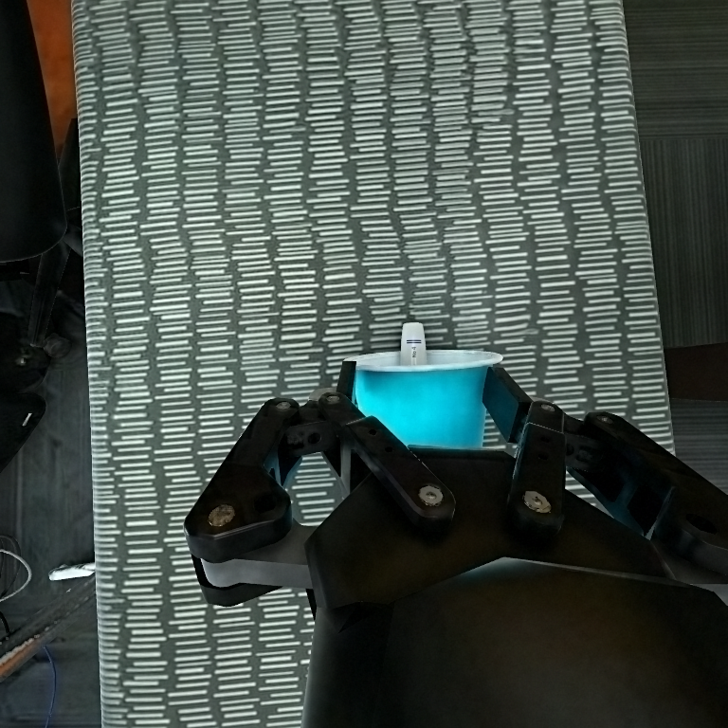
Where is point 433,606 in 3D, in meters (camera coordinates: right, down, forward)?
(0.009, 0.031, 0.039)

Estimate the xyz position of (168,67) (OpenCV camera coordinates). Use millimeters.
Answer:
(-163, -247, 250)

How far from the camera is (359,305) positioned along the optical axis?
243mm

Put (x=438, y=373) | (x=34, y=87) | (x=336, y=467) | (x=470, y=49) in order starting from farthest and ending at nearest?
(x=34, y=87)
(x=470, y=49)
(x=438, y=373)
(x=336, y=467)

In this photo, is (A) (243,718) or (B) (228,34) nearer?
(A) (243,718)

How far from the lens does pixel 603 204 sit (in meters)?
0.244

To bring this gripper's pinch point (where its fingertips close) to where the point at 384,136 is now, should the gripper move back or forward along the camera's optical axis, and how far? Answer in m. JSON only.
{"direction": "forward", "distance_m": 0.076}

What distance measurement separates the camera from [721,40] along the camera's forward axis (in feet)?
2.790

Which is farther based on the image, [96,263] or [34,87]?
[34,87]

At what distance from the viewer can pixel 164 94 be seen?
0.819 feet

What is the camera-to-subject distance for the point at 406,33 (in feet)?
0.823

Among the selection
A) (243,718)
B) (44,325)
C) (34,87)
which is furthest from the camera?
(44,325)

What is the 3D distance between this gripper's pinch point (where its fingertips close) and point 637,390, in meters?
0.199

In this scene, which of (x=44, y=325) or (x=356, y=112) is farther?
(x=44, y=325)

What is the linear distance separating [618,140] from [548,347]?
181mm

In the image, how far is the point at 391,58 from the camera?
0.821ft

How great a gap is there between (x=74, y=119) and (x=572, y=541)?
49.36 inches

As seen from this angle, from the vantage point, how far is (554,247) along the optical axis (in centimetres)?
24.3

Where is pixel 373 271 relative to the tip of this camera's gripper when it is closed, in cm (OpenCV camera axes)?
(-2.3, -8.1, 7.2)

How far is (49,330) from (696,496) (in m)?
1.178

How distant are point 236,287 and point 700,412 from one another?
1.182 metres

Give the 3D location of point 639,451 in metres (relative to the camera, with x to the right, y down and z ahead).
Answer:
(0.088, 0.028, 0.096)

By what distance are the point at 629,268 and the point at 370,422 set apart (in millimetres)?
274

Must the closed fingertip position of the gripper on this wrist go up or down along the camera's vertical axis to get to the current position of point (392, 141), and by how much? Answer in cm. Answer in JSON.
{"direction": "up", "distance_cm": 18.9}

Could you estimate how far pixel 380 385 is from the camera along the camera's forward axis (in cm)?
16.1

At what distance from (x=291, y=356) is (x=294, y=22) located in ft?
0.923

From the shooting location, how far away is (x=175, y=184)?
0.246 meters
